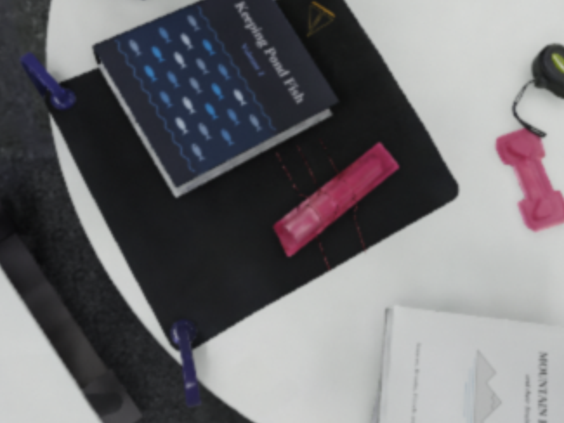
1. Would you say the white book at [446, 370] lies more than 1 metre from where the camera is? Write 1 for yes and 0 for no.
0
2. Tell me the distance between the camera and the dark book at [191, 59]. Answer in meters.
About 0.843 metres
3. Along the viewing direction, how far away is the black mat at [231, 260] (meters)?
About 0.838 metres
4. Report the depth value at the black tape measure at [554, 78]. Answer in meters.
About 0.937 metres
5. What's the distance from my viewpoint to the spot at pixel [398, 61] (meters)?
About 0.942 metres
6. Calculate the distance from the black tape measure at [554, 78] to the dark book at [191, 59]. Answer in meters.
About 0.521 metres
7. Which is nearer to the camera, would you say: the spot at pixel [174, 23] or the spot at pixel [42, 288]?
The spot at pixel [174, 23]
